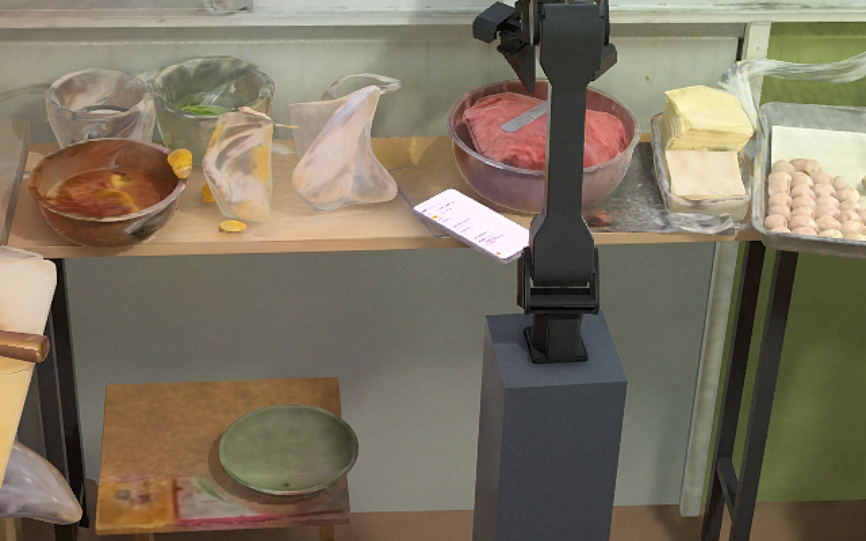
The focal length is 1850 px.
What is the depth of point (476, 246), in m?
2.284
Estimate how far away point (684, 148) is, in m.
2.410
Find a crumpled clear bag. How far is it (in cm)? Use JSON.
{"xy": [341, 131], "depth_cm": 228.8}
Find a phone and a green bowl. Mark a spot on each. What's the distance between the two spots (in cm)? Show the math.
Phone: at (460, 214), depth ≈ 234.1 cm
Green bowl: at (265, 447), depth ≈ 251.7 cm
Gap in the image plane ≈ 40.7 cm
Depth gap = 251.7 - 234.1 = 17.6 cm
Total distance = sqrt(gap in the image plane^2 + depth gap^2) = sqrt(40.7^2 + 17.6^2) = 44.3 cm
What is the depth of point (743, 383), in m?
2.750
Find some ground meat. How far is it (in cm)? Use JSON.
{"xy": [493, 111], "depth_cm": 237.6}
